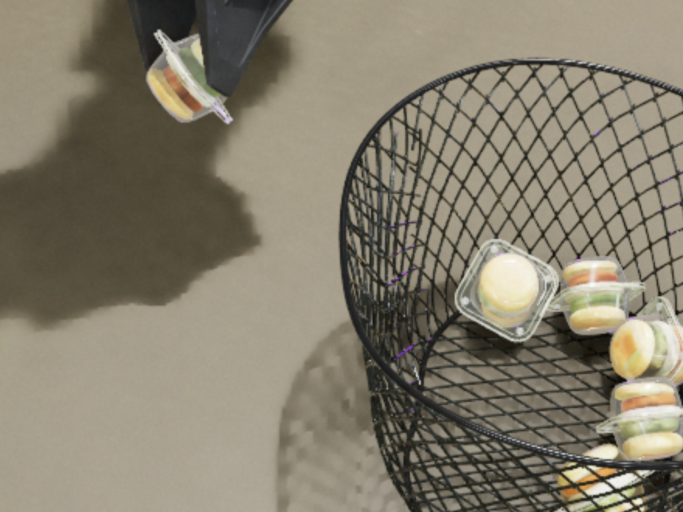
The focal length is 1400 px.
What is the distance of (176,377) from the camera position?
56.3cm

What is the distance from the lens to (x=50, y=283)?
593mm

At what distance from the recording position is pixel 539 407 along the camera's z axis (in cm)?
56.3

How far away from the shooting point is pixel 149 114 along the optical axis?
2.207 feet

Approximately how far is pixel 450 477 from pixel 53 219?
211 millimetres

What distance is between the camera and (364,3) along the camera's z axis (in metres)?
0.75

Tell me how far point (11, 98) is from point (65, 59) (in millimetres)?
38

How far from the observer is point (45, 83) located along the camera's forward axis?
2.241 feet

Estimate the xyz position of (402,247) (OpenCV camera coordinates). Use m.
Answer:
(0.024, -0.003, 0.548)

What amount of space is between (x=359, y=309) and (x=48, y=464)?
133mm

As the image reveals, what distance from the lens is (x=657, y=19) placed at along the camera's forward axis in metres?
0.76

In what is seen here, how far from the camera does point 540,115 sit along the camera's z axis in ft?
2.27

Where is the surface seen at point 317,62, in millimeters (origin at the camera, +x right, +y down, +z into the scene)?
(-12, -98, 709)
